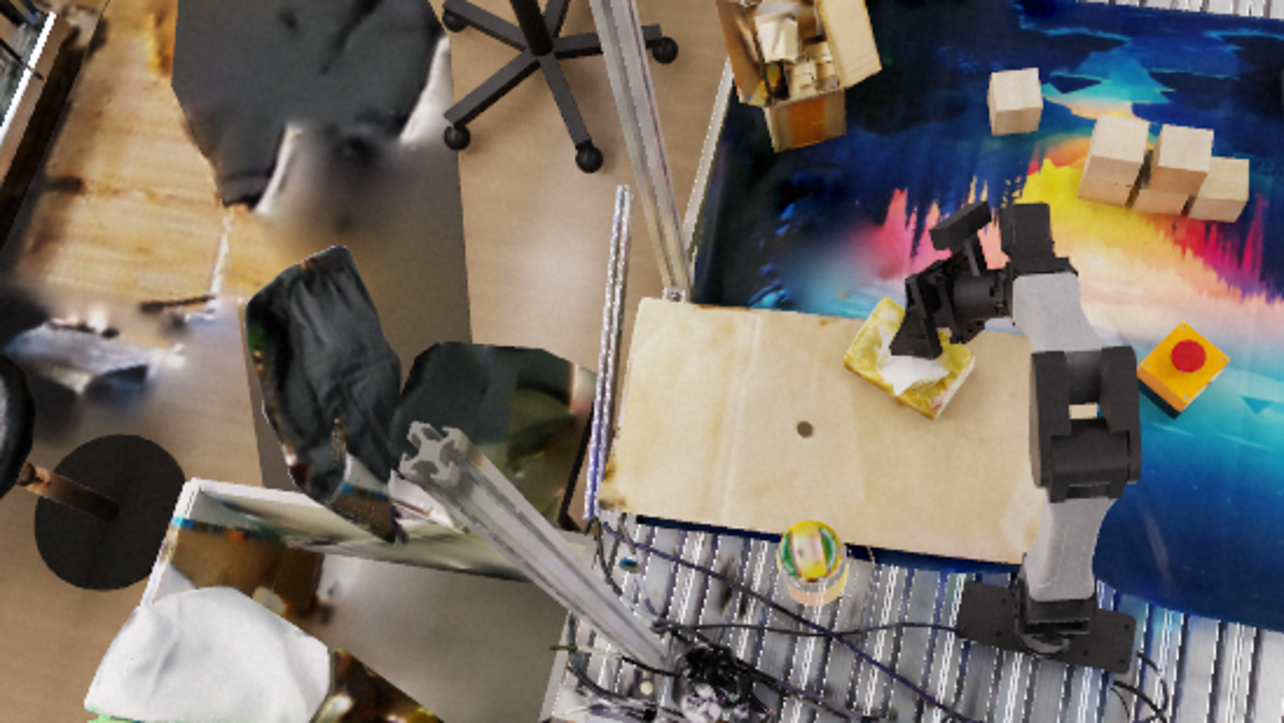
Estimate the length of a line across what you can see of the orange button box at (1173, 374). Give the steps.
True span ~ 9.5 cm
Edges: (1150, 400), (1206, 339)
Apparent span = sqrt((1206 - 1150)**2 + (400 - 339)**2) = 83 px
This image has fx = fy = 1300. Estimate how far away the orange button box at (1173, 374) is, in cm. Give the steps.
Distance from the camera = focal length * true span / apparent span = 1300 * 9.5 / 83 = 148.8 cm
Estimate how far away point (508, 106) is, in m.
2.68
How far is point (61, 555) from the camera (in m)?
2.46
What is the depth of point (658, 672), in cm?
147.9
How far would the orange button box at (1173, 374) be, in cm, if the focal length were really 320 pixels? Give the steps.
Distance from the camera = focal length * true span / apparent span = 320 * 9.5 / 83 = 36.6 cm
